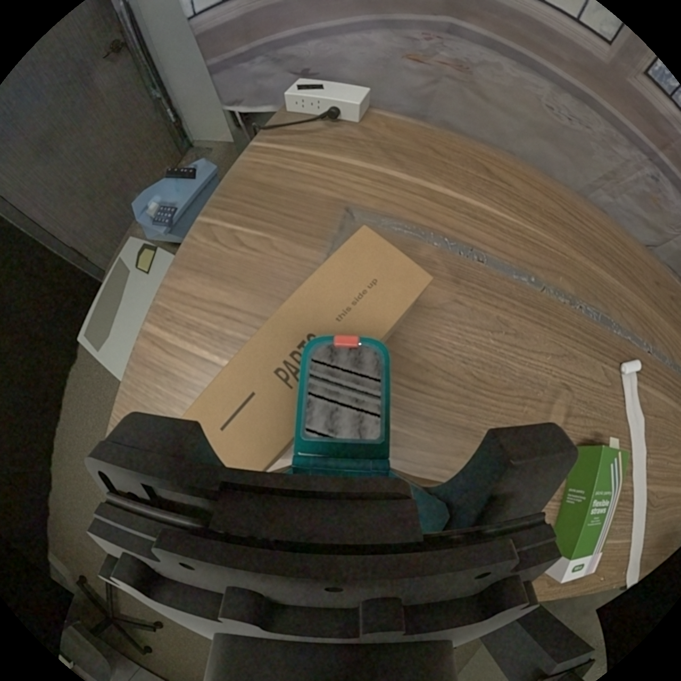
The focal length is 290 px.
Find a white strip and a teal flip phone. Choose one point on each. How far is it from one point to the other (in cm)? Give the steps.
White strip: at (629, 375), depth ≈ 31.8 cm
Teal flip phone: at (327, 408), depth ≈ 15.2 cm
Difference in the image plane ≈ 49.1 cm
Depth difference = 31.8 − 15.2 = 16.6 cm
Total distance = √(difference in the image plane² + depth difference²) = √(49.1² + 16.6²) = 51.8 cm
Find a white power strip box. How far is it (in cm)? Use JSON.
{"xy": [315, 99], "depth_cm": 38.5}
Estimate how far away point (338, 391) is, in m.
0.15
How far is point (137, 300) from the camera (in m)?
1.03
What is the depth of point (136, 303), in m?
1.02
